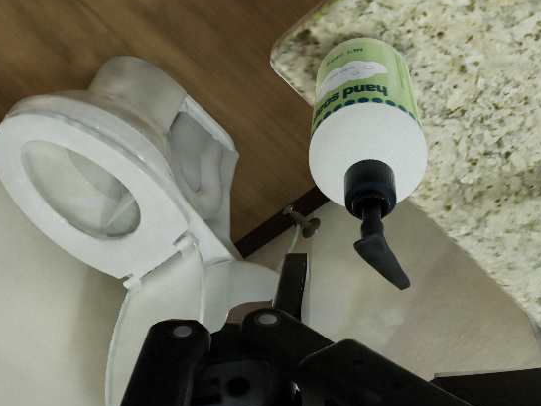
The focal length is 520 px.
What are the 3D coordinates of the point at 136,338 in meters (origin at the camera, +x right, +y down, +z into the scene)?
(-0.289, 0.288, 1.070)

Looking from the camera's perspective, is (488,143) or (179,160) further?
(179,160)

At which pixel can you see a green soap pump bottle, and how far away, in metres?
(376, 82), 0.290 metres

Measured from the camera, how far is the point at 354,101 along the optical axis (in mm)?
275

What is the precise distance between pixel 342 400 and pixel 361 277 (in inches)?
40.49

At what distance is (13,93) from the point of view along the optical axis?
1.405 metres

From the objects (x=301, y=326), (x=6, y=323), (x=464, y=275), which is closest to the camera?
(x=301, y=326)

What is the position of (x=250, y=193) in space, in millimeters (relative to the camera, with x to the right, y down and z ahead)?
(-58, -29, 1536)

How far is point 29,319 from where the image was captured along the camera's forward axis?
1271 millimetres

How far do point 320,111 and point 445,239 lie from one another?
0.738 m

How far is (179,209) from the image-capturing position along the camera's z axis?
1.036 metres

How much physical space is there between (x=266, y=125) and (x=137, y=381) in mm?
1310

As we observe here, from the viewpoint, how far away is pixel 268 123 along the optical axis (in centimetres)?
137.6

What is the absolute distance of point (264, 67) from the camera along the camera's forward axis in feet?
4.176

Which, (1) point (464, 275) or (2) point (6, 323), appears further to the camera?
(2) point (6, 323)

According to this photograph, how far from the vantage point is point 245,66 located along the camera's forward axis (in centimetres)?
127.5

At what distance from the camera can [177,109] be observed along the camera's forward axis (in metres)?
1.291

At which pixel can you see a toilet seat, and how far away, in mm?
(35, 123), 938 mm

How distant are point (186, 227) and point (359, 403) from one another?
0.995m
